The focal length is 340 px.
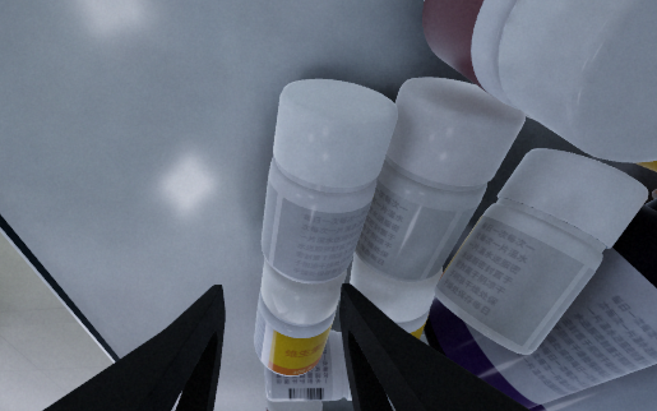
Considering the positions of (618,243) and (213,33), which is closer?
(213,33)

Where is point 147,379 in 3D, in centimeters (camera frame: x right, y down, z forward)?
(-3.2, 3.1, 5.6)

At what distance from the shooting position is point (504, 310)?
99mm

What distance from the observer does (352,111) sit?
0.08 meters

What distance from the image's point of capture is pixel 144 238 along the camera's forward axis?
12.3 cm

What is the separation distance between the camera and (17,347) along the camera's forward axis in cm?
134.0

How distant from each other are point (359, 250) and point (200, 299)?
5.0 cm

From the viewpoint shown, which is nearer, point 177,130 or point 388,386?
point 388,386

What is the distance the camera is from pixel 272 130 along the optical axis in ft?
0.34

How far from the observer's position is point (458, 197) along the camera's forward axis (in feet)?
0.29

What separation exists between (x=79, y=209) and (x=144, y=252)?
2.9cm

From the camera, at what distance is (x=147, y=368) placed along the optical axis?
0.06 meters

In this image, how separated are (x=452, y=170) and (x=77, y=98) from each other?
103mm

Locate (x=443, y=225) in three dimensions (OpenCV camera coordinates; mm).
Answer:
(28, 5, 93)

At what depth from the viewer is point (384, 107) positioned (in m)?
0.08

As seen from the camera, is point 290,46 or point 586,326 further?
point 586,326
